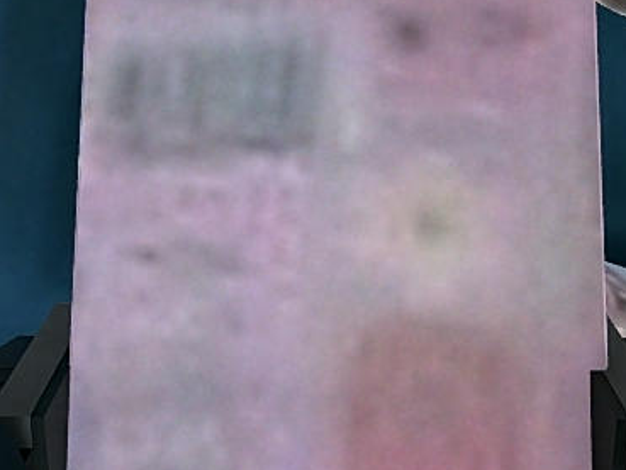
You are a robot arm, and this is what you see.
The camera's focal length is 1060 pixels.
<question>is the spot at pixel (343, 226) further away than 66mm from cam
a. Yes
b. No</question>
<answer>a</answer>
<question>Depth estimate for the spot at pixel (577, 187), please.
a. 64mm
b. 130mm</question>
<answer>b</answer>
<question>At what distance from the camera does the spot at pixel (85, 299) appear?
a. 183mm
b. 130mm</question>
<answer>b</answer>
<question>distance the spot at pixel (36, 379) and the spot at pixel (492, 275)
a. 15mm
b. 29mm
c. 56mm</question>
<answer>c</answer>
